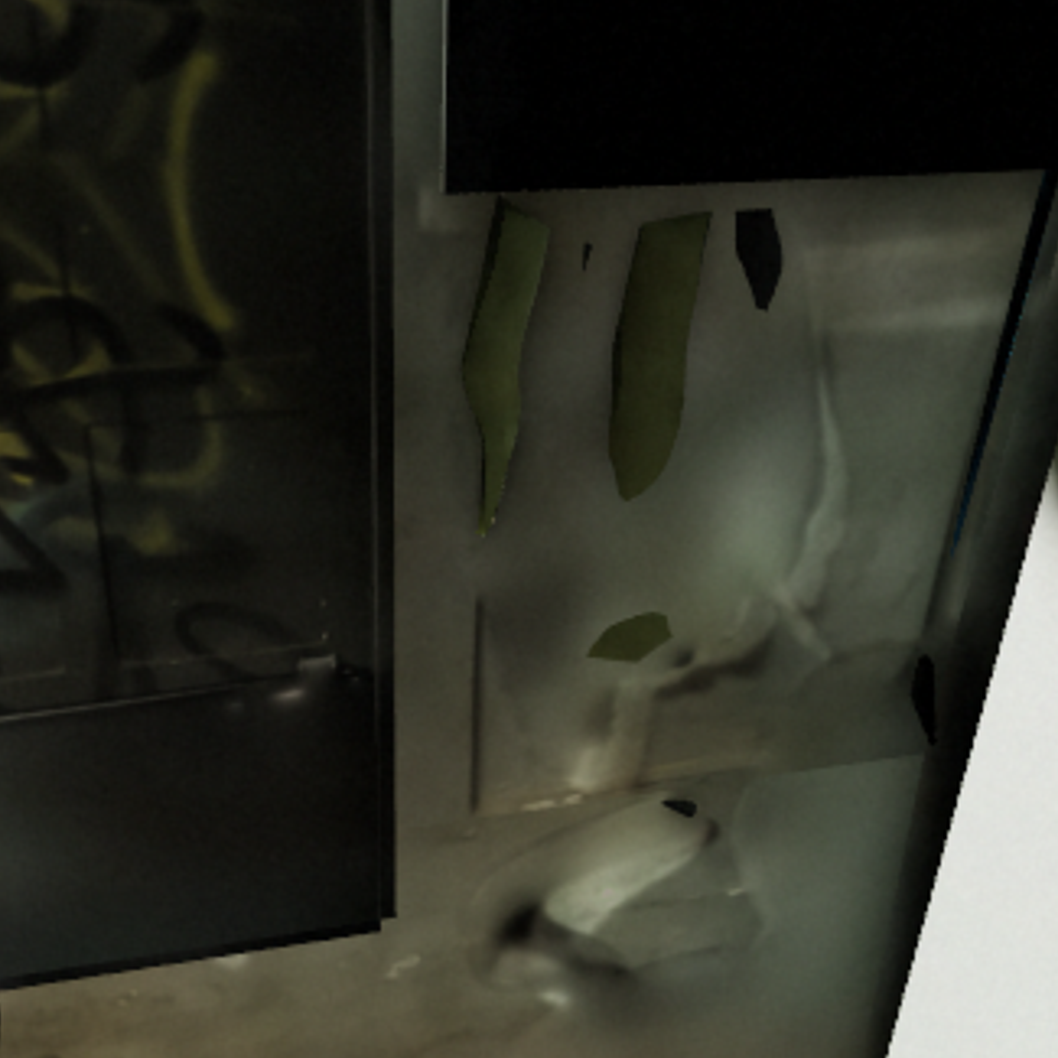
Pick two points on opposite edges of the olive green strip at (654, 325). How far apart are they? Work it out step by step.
Actual size ≈ 27.2 cm
Edges: (628, 500), (671, 218)
Apparent size = sqrt((671 - 628)^2 + (500 - 218)^2) = 285 px
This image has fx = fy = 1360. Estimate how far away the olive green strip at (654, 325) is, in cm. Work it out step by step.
Depth = focal length * actual size / apparent size = 1360 * 27.2 / 285 = 129.8 cm
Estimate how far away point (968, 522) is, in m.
1.487
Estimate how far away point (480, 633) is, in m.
1.386
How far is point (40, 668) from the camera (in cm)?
112.3
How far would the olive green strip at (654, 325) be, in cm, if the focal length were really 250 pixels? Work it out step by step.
Depth = focal length * actual size / apparent size = 250 * 27.2 / 285 = 23.9 cm
